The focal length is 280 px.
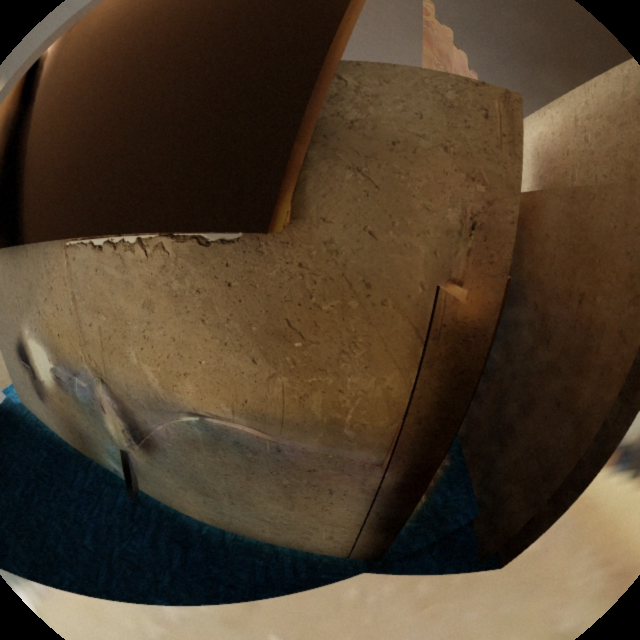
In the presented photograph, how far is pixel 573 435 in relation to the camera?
658 mm

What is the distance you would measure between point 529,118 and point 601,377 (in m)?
1.638

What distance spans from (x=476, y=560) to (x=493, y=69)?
97.87 inches

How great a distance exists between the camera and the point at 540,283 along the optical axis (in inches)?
41.24

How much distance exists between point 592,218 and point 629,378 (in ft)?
1.950

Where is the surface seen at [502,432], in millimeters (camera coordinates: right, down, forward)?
(957, 590, 1183)

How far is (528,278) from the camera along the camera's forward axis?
45.77 inches

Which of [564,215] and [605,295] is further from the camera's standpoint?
[564,215]

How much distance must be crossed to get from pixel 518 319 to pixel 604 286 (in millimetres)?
642

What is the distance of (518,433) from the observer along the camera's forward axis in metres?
1.033

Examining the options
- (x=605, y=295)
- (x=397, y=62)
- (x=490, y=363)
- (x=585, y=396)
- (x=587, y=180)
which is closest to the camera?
(x=605, y=295)

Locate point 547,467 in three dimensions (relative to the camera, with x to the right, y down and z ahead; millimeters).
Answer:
(896, 581, 745)

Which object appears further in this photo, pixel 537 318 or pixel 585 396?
pixel 537 318

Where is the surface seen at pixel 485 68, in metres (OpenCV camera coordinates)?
(0.828, -1.258, 0.829)

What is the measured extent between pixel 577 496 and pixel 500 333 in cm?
102.7

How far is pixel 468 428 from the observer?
1622 millimetres

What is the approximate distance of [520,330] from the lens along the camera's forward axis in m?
1.204

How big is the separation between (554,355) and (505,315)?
546mm

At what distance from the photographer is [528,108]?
1.038 m

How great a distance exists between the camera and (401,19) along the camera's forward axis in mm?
642

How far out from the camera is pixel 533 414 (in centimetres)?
95.3

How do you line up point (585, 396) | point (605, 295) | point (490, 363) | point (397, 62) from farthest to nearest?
point (490, 363) > point (397, 62) > point (585, 396) > point (605, 295)
